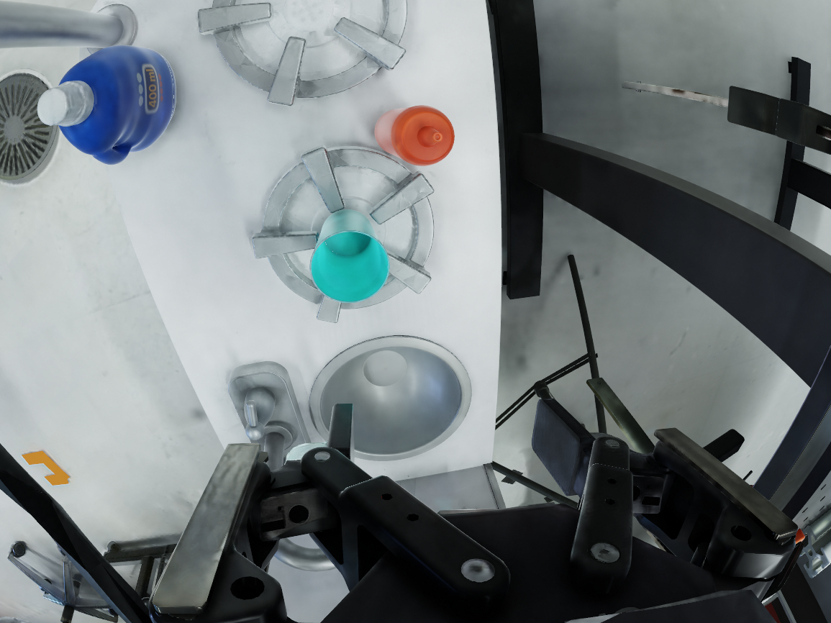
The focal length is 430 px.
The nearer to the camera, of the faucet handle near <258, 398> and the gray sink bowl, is the faucet handle.
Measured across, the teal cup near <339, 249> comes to 0.048 meters.
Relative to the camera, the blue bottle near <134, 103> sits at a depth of 0.189 meters.
